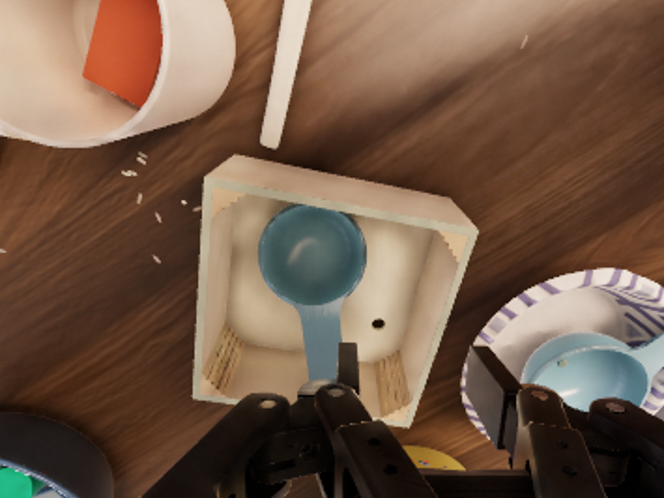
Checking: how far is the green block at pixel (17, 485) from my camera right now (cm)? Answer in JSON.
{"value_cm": 26.3}

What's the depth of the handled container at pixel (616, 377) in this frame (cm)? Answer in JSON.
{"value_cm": 28.8}

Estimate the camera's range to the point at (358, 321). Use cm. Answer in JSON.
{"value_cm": 29.0}

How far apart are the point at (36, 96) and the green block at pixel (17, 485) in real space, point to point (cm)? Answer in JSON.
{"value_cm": 23.6}

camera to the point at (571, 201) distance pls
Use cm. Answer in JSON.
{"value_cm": 26.2}

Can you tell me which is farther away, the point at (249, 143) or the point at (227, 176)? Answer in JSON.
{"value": "point at (249, 143)"}

